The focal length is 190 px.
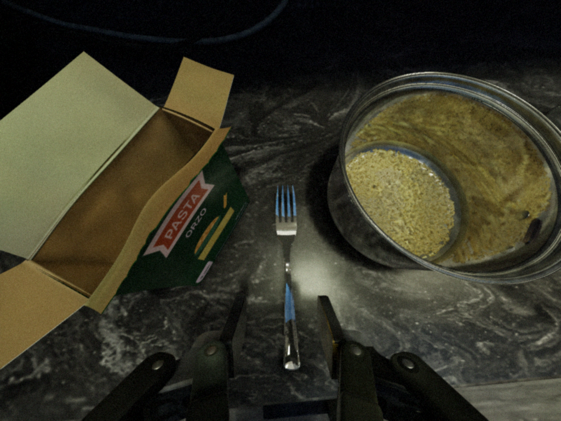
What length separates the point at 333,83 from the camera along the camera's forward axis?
296 millimetres

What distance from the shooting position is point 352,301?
200 millimetres

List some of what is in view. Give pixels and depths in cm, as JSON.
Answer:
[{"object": "fork", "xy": [290, 350], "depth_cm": 18.4}, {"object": "silver pot", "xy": [447, 128], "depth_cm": 19.9}, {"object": "pasta box", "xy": [103, 195], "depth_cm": 11.6}]

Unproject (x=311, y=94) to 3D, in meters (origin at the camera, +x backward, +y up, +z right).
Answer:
(-0.290, 0.182, 0.048)

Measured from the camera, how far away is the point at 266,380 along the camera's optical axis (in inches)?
7.10

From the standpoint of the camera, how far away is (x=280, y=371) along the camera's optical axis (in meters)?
0.182

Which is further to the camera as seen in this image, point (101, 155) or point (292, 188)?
point (292, 188)

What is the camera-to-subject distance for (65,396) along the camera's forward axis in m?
0.179

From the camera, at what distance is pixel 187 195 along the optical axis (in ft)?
0.384

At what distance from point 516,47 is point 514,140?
12.77 inches

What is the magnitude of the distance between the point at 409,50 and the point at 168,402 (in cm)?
49.8

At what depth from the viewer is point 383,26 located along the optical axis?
13.25 inches

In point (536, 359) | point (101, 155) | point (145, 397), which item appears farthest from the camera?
point (536, 359)

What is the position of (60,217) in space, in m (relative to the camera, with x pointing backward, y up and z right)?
(-0.100, -0.004, -0.118)

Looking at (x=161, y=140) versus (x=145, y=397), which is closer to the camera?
(x=145, y=397)

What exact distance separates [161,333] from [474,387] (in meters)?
1.415

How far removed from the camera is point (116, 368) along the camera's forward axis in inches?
7.29

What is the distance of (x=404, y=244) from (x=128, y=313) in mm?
310
